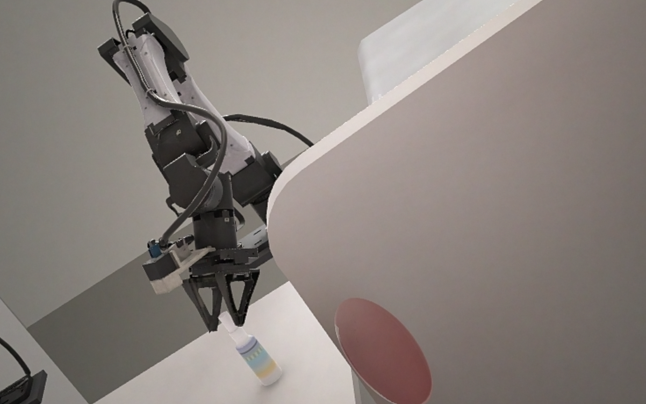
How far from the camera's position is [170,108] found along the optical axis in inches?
84.12

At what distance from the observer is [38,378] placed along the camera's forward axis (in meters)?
2.658

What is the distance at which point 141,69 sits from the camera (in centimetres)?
221.2

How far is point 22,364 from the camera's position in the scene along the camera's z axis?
2631 millimetres

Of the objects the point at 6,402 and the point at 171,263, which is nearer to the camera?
the point at 171,263

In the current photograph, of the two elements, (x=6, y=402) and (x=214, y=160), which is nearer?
(x=214, y=160)

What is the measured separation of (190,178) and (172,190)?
27 millimetres

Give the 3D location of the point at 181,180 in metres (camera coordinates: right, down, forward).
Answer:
(-0.183, -0.028, 2.038)

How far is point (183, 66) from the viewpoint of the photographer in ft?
7.722

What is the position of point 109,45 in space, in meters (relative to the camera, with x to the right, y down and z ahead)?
(-0.306, -0.225, 2.262)

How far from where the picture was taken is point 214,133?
6.958ft

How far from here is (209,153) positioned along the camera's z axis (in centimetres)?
208.9

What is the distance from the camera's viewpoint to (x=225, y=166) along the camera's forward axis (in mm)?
2440

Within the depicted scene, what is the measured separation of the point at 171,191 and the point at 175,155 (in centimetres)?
9.1

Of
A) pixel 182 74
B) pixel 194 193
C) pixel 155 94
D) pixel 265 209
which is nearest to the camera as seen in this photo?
pixel 194 193

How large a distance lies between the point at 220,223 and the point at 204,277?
8.6 centimetres

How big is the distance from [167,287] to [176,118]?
243 mm
